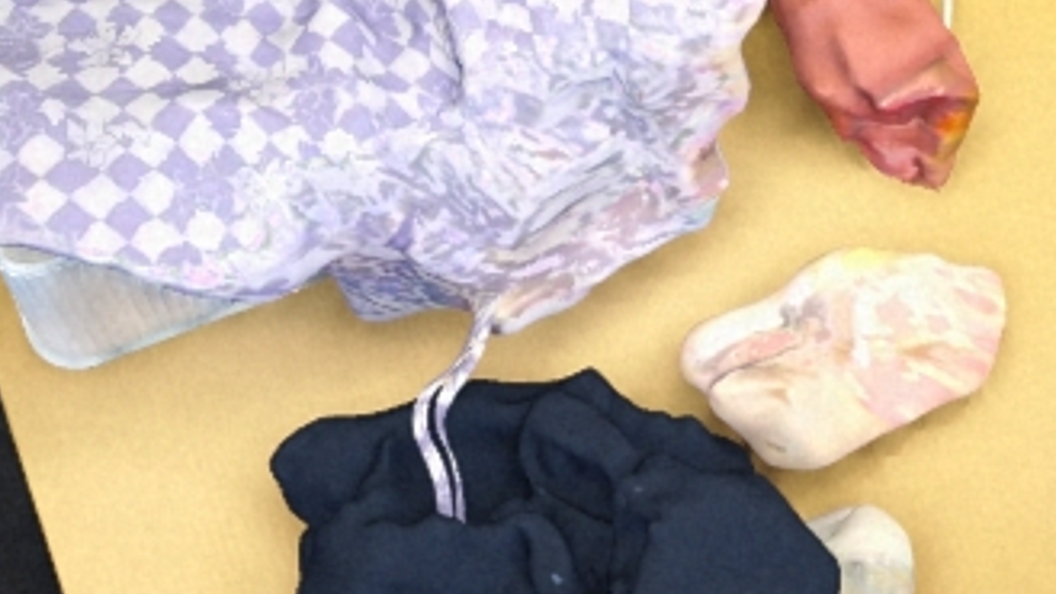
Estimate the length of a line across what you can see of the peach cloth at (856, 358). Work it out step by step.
Real size ~ 9.5 cm
Edge pixels: (808, 263), (893, 430)
Apparent size = sqrt((893 - 808)**2 + (430 - 263)**2) = 187 px
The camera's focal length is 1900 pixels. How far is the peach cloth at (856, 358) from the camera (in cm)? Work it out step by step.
Depth = focal length * real size / apparent size = 1900 * 9.5 / 187 = 96.5 cm
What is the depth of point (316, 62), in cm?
84.3
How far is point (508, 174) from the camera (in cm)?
86.9
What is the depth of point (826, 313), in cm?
97.0
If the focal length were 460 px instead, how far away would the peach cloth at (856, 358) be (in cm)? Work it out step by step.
Depth = focal length * real size / apparent size = 460 * 9.5 / 187 = 23.4 cm
